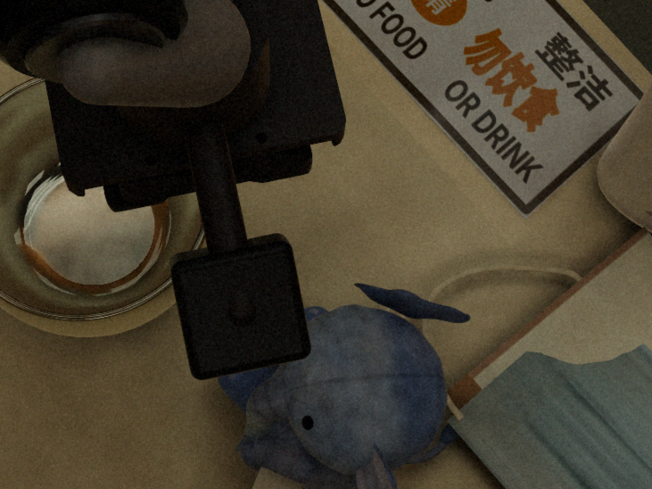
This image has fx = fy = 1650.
(1) Farther one, the spot at <104, 58> or the spot at <499, 430>?
Solution: The spot at <499, 430>
(2) Can you tell if the blue plush toy at <369, 400> is more than 40 inches away from the camera? Answer yes or no.
Solution: No
(3) I need to know: is the spot at <259, 389> nearer the camera than the spot at <575, 13> is? Answer yes or no.
Solution: Yes
(4) Work out how far the spot at <68, 197> is from the camera's viewpoint. Give it in inches. Roughly is fine. Don't use digits.
Solution: Twenty-nine inches
